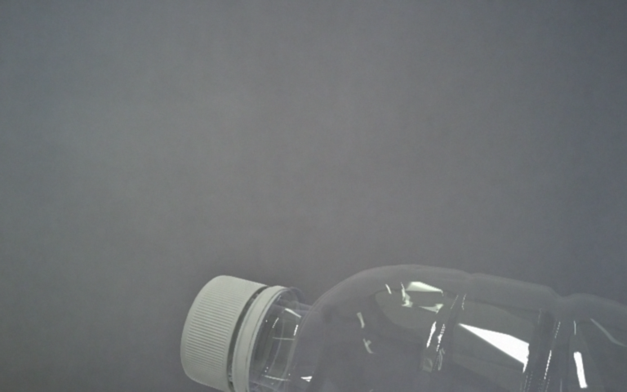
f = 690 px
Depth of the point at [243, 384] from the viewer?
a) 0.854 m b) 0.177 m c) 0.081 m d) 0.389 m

b) 0.177 m

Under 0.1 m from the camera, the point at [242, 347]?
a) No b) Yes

a) No

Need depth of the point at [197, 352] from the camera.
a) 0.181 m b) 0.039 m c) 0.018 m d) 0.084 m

a) 0.181 m

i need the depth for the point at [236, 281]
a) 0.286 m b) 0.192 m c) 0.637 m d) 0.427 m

b) 0.192 m

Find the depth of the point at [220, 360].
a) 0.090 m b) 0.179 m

b) 0.179 m

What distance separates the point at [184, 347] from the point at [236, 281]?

0.023 m

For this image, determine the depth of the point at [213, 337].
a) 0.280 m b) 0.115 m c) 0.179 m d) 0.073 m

c) 0.179 m

